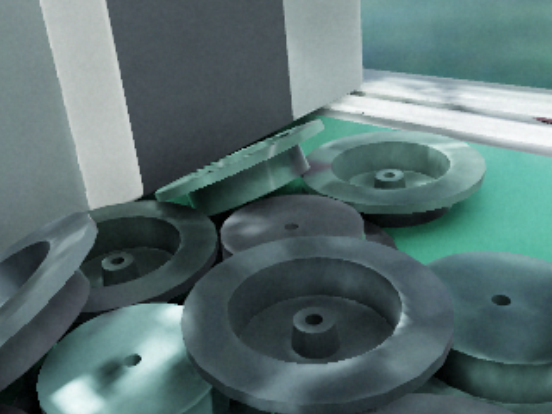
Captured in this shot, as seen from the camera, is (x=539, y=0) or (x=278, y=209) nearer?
(x=278, y=209)

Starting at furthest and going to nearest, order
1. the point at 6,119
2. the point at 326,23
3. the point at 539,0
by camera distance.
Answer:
the point at 539,0 → the point at 326,23 → the point at 6,119

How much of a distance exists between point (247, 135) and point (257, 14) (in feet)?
0.112

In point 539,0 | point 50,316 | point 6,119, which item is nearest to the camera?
point 50,316

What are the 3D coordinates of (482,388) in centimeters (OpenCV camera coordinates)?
(2.9, 2.5, 9.2)

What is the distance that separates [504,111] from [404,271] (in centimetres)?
10.7

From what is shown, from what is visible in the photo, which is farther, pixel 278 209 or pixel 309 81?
pixel 309 81

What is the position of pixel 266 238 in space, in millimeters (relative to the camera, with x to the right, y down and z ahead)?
(-2, 6, 123)

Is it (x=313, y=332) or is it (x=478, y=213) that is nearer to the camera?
(x=313, y=332)

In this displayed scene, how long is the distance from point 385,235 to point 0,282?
0.076 metres

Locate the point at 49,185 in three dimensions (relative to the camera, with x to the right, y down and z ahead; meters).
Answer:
(-0.051, -0.005, 0.136)

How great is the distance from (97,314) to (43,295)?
0.027m

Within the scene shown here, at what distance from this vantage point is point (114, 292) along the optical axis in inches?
4.36

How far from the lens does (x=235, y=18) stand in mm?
166

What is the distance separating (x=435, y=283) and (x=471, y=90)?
126 mm

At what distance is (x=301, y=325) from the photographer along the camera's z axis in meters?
0.100

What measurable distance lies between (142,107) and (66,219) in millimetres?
53

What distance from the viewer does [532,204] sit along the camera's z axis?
0.478ft

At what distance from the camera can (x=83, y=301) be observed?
0.094 m

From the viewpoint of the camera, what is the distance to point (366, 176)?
0.161 meters

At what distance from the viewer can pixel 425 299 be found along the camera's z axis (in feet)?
0.323

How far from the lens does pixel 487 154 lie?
0.171 metres

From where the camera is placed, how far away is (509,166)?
0.164 m
